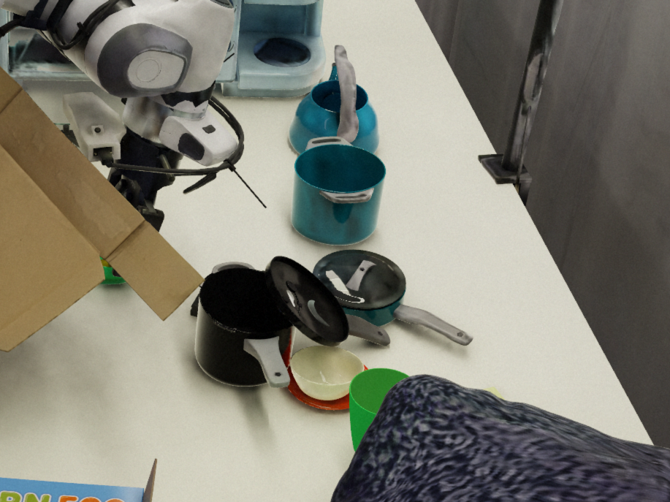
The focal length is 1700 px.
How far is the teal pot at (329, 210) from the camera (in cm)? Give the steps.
Real size ≈ 11.1 cm
Opposite edges: (293, 184), (381, 197)
Size in the image = √((381 - 293)² + (197 - 184)²) = 89 px
Distance from the camera = focal length × real size / size in the image = 1700 × 11.1 / 89 = 212.0 cm
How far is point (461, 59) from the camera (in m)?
3.162
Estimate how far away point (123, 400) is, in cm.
186.1
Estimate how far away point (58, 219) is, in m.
1.801
